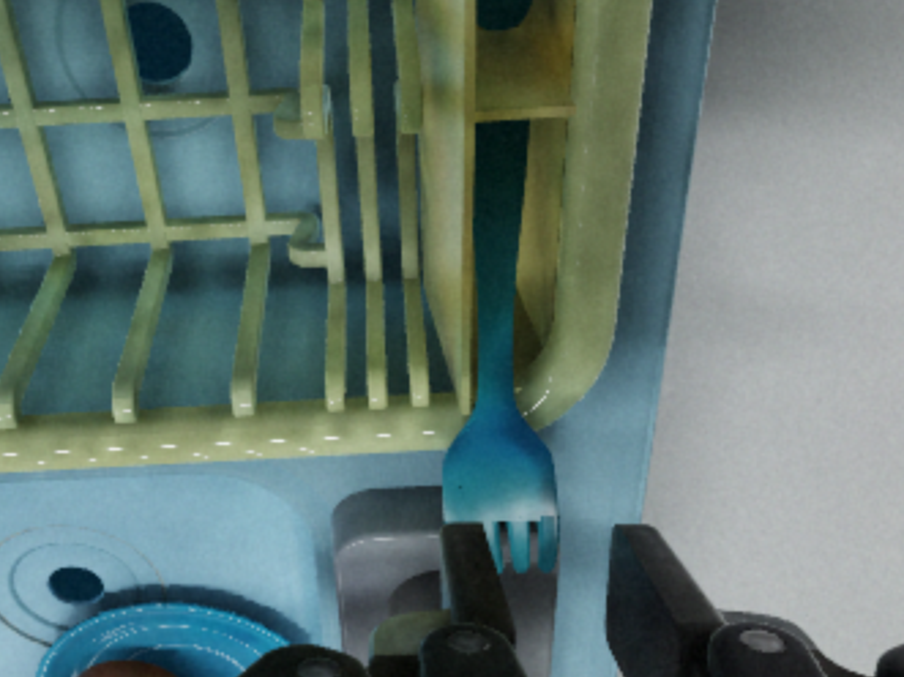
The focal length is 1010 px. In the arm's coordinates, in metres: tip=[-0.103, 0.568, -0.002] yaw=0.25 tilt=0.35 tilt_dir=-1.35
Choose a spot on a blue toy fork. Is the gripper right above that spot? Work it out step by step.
Blue toy fork: pixel (506, 465)
Going straight down, the gripper lands at: (514, 427)
Gap right in the image: about -0.002 m
Gap up in the image: about -0.007 m
Image right, in the arm's axes = (cos(yaw), sin(yaw)) = (cos(0.25), sin(0.25)) = (0.969, 0.247)
Image up, in the arm's axes = (-sin(yaw), cos(yaw)) = (-0.247, 0.969)
Move = gap right * image right + gap up * image up = -0.002 * (0.969, 0.247) + (-0.007) * (-0.247, 0.969) = (0.000, -0.007) m
New position = tip + move = (-0.103, 0.568) + (0.000, -0.007) = (-0.103, 0.561) m
Length of the move = sqrt(0.000^2 + (-0.007)^2) = 0.007 m
Lined up (within 0.02 m)? 0.007 < 0.02, so yes
